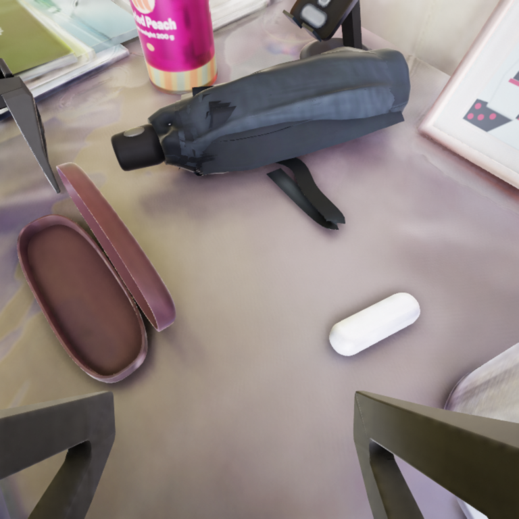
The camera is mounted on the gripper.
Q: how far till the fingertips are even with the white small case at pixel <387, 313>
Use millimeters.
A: About 153 millimeters along the axis.
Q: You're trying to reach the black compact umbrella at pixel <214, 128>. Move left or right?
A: Left.
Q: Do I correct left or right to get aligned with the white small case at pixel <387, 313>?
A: Easy: right.
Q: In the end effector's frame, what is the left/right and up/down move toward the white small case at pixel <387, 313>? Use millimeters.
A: You'd move 95 millimeters right and 15 millimeters down.
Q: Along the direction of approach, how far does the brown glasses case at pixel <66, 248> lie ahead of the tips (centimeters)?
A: I'd say 20.6 centimeters.
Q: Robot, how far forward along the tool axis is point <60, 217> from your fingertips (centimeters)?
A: Approximately 21.5 centimeters.
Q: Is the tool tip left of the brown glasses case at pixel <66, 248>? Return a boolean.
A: false
